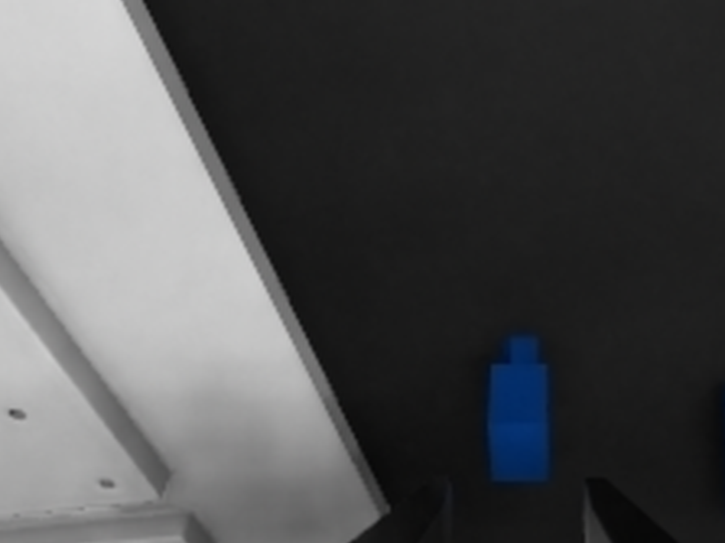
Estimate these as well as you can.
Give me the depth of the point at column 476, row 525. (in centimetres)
25.6
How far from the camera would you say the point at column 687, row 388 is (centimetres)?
20.1
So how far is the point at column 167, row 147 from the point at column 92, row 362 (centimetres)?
6.9
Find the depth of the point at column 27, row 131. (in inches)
6.6
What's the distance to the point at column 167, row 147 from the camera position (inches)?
6.5
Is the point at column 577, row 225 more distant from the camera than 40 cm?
No
